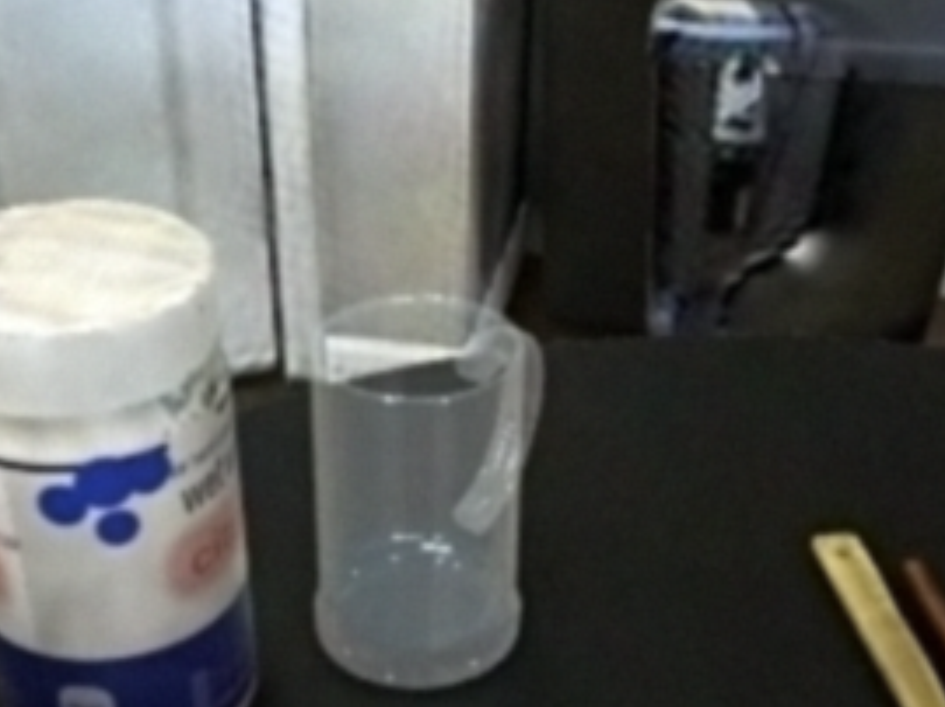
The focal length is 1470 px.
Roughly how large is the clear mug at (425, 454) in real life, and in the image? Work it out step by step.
Real span ≈ 17.1 cm
Edges: (425, 294), (425, 688)
Span in pixels = 688 - 294 = 394 px
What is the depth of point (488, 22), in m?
2.027
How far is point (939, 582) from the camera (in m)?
0.713
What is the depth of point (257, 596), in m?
0.701
